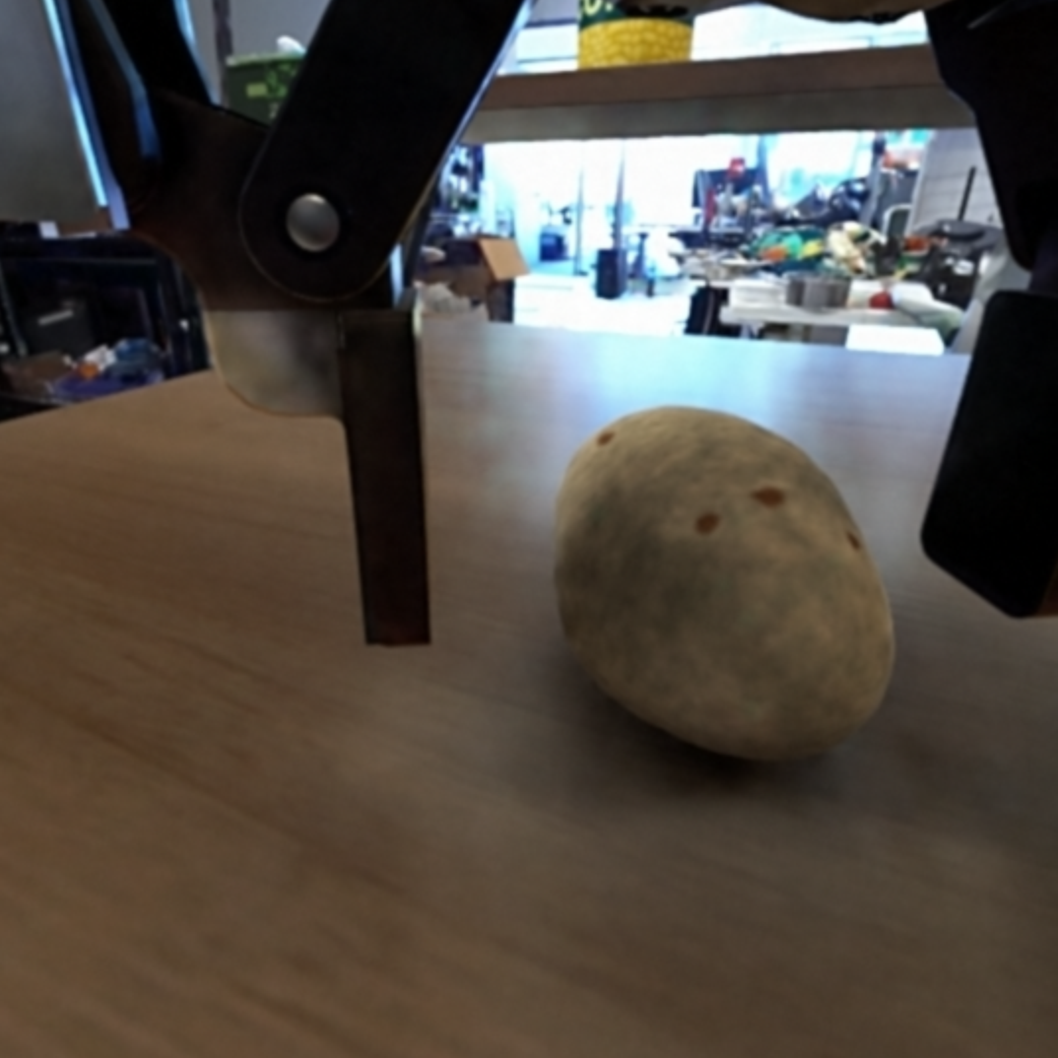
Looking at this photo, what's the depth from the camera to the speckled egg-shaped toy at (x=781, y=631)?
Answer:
The distance between the lens and the speckled egg-shaped toy at (x=781, y=631) is 6.9 centimeters.
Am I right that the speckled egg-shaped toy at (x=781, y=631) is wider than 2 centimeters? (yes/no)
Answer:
Yes.
